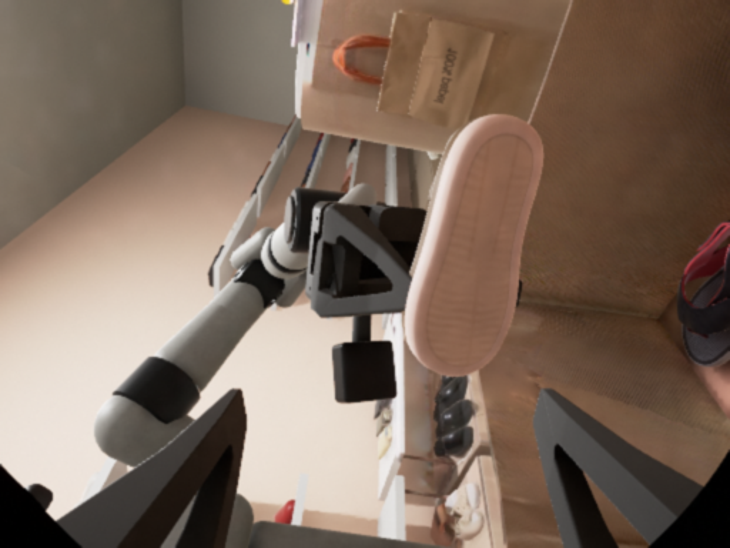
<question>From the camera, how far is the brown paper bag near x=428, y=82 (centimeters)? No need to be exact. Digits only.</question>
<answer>98</answer>
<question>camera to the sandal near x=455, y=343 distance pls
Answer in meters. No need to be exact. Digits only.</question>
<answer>0.24</answer>
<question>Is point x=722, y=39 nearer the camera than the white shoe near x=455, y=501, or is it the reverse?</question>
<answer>point x=722, y=39</answer>
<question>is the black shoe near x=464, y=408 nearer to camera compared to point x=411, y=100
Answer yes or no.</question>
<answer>no</answer>
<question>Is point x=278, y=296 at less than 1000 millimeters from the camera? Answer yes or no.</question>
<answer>yes</answer>
